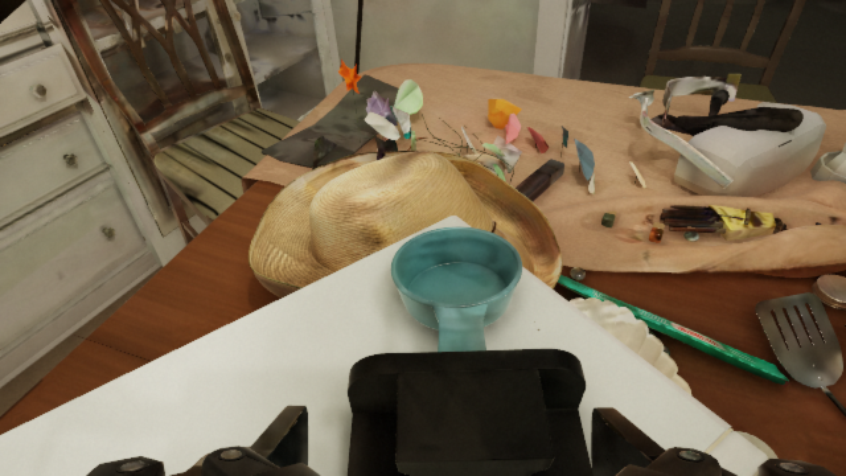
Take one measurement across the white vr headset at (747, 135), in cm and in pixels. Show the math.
Actual span ≈ 22.0 cm
Edges: (650, 135), (823, 135)
Span in pixels = 823 - 650 = 173 px
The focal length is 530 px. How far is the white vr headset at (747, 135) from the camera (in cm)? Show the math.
Distance = focal length * actual span / span in pixels = 530 * 22.0 / 173 = 67.4 cm
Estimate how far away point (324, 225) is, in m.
0.520
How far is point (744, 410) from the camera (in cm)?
47.0
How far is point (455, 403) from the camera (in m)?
0.206
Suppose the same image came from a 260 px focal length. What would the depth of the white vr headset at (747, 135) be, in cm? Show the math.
Distance = focal length * actual span / span in pixels = 260 * 22.0 / 173 = 33.1 cm
